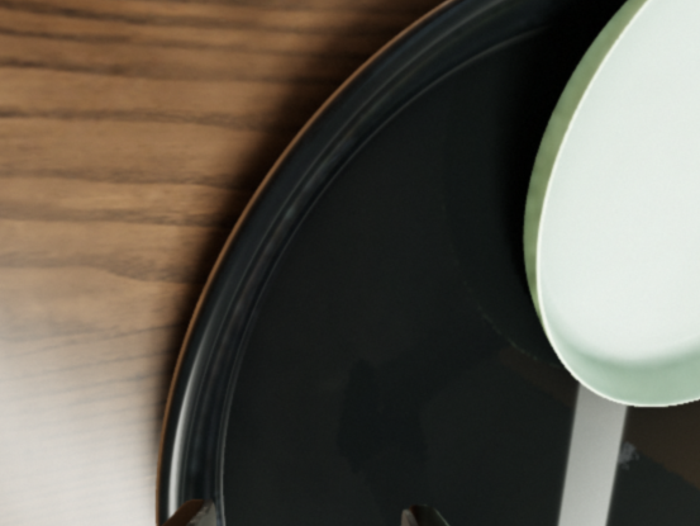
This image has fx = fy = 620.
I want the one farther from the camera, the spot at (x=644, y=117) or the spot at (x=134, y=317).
the spot at (x=644, y=117)
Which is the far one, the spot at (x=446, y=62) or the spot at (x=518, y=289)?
the spot at (x=518, y=289)
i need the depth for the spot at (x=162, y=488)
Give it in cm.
approx. 17.6 centimeters
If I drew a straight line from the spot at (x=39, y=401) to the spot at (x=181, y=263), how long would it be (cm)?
approx. 5.8 centimeters
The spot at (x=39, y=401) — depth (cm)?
approx. 17.7 centimeters
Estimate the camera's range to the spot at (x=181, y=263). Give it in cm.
approx. 18.5 centimeters
